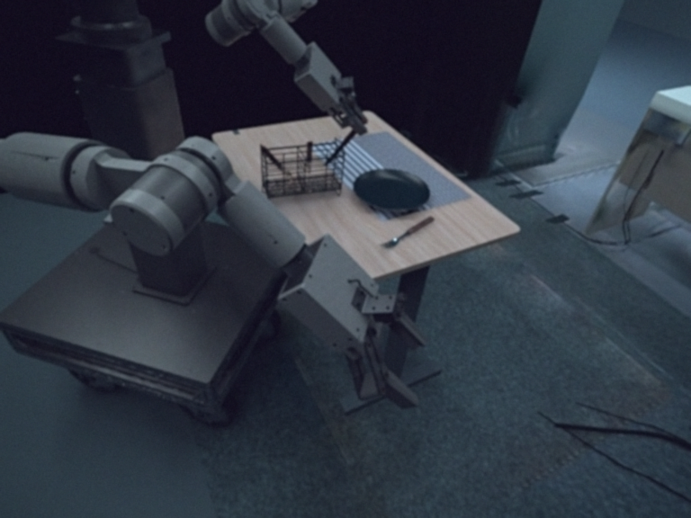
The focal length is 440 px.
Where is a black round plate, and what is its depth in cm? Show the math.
Position in the image: (408, 193)
Endpoints: (353, 189), (429, 189)
Size in the image = 429 - 353 = 76 px
True size ≈ 21.0 cm
Depth = focal length · true size / size in the image = 440 · 21.0 / 76 = 121.6 cm
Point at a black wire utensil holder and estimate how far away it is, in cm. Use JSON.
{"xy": [284, 162], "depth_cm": 106.0}
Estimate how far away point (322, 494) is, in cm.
124.8
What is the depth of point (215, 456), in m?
1.307
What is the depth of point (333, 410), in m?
1.446
